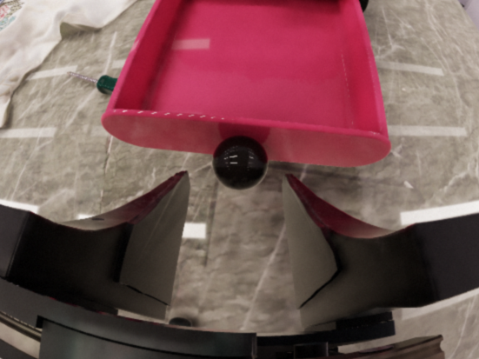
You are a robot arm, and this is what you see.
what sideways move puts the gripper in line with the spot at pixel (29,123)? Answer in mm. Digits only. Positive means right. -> -273
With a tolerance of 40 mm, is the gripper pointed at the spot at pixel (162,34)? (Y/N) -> N
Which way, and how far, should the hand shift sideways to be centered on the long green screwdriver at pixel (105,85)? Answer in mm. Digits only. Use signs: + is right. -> -151
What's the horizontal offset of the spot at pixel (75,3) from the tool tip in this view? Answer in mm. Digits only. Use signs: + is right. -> -246
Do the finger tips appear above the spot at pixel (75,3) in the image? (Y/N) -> N
